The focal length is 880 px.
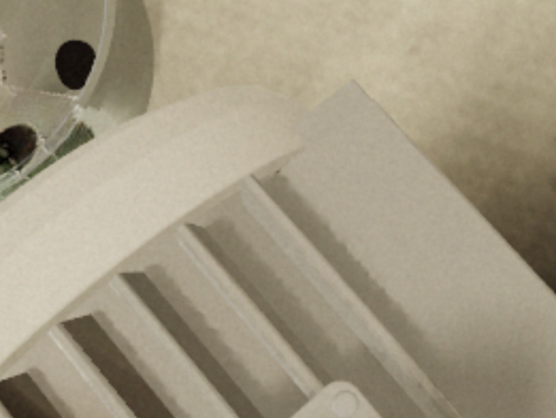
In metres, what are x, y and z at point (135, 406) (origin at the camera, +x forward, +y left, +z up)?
(0.172, 0.028, -0.038)

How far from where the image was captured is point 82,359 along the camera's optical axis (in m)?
0.170

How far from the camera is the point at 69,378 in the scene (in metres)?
0.188

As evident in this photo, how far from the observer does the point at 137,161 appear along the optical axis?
19.3 centimetres

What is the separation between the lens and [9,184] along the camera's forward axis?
1200mm

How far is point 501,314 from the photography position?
0.197 m

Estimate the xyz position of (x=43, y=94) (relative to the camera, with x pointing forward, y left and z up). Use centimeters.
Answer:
(123.0, 32.6, 15.9)

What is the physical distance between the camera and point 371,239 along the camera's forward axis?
0.201m

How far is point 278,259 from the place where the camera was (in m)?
0.202

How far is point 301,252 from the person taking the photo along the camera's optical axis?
0.595ft

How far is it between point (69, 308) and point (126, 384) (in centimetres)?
2.2

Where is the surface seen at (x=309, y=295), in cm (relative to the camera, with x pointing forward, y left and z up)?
(20.0, -0.7, -2.0)

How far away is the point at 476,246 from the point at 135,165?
0.079 meters

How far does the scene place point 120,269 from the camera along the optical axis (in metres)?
0.189

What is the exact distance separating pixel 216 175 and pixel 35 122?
1097 mm
